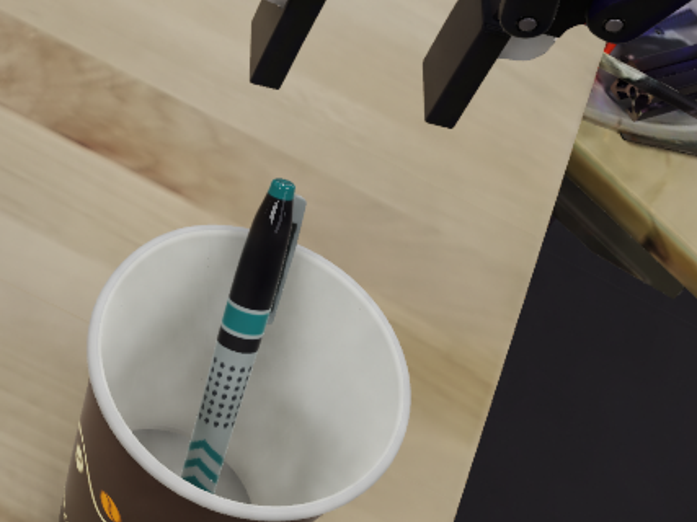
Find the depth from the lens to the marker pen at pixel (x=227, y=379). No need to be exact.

46 cm

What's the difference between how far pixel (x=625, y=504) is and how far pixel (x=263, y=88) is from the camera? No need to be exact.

106 cm

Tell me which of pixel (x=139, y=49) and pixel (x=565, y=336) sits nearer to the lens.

pixel (x=139, y=49)

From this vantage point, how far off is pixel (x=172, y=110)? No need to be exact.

62 cm

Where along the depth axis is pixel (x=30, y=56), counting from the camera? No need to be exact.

61 cm

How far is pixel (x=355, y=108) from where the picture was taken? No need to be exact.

65 cm

